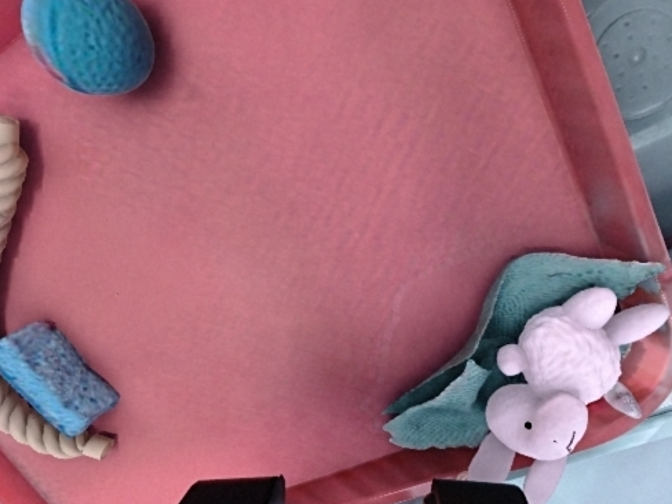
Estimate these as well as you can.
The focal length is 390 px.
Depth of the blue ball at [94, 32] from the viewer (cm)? Roughly 13.5 cm.
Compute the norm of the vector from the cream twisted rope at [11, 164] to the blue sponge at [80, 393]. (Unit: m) ~0.123 m
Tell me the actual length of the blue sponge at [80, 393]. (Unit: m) Maybe 0.063 m.
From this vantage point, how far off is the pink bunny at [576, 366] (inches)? Around 5.8 in.
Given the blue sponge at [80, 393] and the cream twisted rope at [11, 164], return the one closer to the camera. The cream twisted rope, it seems.
